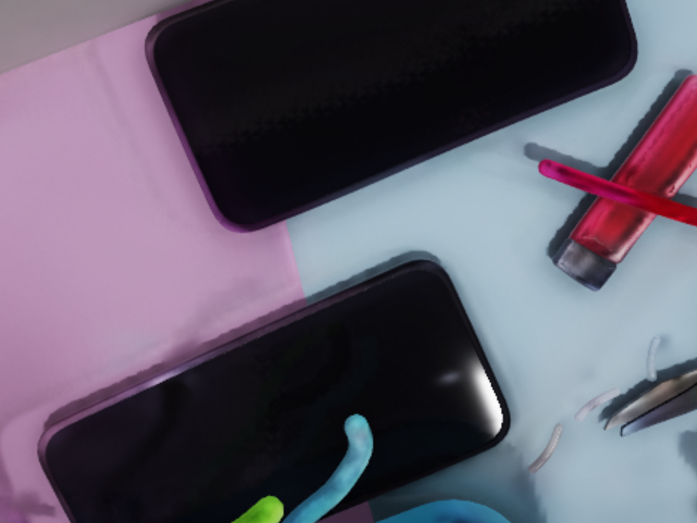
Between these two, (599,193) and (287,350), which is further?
(287,350)

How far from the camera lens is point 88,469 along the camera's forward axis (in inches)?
10.85

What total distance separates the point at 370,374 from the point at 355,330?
1.8 cm

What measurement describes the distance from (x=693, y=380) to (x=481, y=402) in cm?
8.4

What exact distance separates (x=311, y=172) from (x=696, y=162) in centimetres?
14.2

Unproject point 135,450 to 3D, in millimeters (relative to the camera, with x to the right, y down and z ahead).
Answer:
(-81, 72, 274)

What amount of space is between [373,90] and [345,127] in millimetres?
17

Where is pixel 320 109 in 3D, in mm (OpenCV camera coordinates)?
(-10, -55, 250)

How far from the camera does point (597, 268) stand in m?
0.251

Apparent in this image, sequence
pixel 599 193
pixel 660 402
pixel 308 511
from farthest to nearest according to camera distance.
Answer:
pixel 660 402
pixel 599 193
pixel 308 511

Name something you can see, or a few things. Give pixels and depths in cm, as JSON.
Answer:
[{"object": "red lighter", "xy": [664, 159], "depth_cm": 24.3}]

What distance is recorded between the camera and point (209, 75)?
249 millimetres

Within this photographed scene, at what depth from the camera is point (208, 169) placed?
25.4 cm

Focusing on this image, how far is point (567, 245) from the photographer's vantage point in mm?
251

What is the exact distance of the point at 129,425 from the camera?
27.3 centimetres

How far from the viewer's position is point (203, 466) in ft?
0.899

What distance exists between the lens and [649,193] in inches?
9.67

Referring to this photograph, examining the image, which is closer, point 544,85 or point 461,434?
point 544,85
